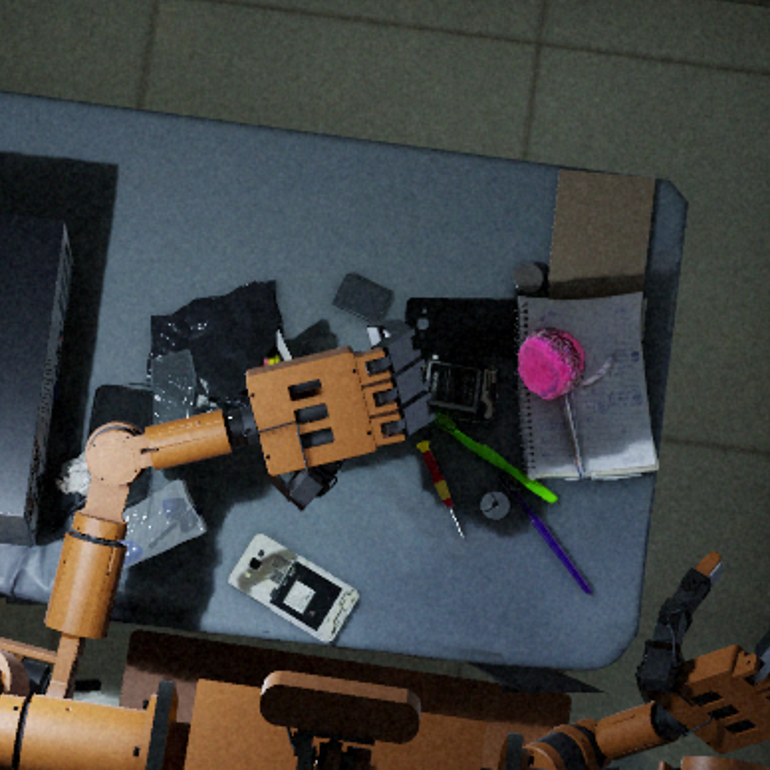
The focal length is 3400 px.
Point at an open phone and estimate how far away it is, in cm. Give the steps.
Pixel: (312, 588)
Opposite edges: (240, 555), (345, 619)
Span in pixels = sqrt((345 - 240)**2 + (619 - 555)**2) = 123 px
Actual span ~ 14.4 cm
Distance from the camera = focal length * actual span / span in pixels = 3400 * 14.4 / 123 = 398.0 cm
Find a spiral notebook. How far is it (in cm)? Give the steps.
Pixel: (610, 455)
Opposite edges: (578, 299), (591, 479)
Span in pixels = sqrt((591 - 578)**2 + (479 - 299)**2) = 180 px
Actual span ~ 21.8 cm
Distance from the camera = focal length * actual span / span in pixels = 3400 * 21.8 / 180 = 411.8 cm
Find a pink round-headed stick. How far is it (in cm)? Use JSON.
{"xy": [560, 354], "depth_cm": 402.0}
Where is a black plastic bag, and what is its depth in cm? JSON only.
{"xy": [233, 346], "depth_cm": 407.2}
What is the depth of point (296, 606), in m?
4.022
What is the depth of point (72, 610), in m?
3.809
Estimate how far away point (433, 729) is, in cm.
343.1
